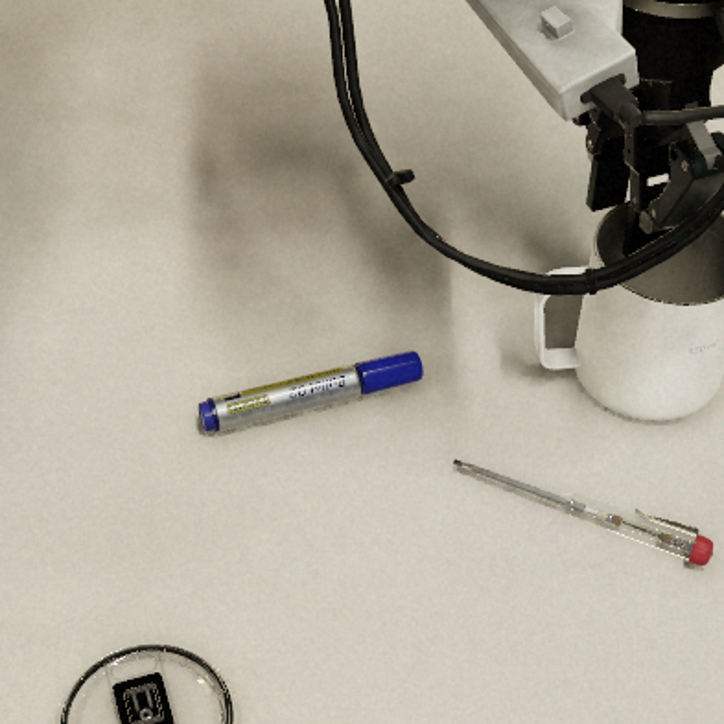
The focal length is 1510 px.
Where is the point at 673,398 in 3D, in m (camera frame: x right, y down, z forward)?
(0.169, 0.020, 0.825)

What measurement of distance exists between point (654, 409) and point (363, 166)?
0.888 feet

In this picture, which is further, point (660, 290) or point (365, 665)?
point (660, 290)

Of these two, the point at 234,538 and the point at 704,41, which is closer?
the point at 704,41

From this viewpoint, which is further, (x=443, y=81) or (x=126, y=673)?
(x=443, y=81)

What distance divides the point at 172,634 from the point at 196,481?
0.312ft

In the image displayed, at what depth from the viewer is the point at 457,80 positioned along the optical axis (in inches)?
41.44

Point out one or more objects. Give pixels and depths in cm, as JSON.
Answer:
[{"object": "small clear screwdriver", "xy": [665, 531], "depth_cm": 77.3}]

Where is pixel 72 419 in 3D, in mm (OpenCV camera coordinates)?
(-160, 32, 835)

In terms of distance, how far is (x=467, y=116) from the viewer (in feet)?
3.36

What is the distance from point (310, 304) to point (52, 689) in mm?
286

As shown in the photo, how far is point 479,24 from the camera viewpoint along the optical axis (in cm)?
109.8

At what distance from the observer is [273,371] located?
33.95 inches

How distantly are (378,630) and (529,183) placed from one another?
35.4 cm

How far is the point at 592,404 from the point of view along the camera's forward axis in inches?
33.49

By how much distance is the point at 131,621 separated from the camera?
0.75 m

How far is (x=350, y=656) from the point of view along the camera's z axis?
737 millimetres

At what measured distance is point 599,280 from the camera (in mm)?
703
